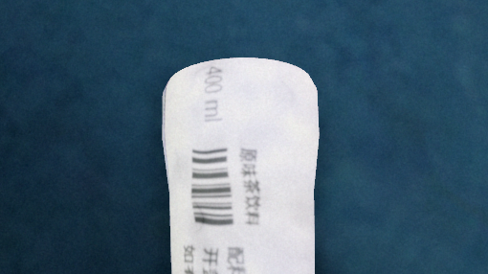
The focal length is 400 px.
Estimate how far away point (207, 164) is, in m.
0.137
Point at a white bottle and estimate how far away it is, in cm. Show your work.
Position in the image: (264, 141)
Opposite edges: (170, 234), (314, 233)
Apparent size = √((314 − 170)² + (234 − 233)²) = 144 px
True size ≈ 5.3 cm
Distance from the camera = focal length × true size ÷ apparent size = 400 × 5.3 ÷ 144 = 14.7 cm
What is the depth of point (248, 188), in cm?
13.5
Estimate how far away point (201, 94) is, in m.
0.139
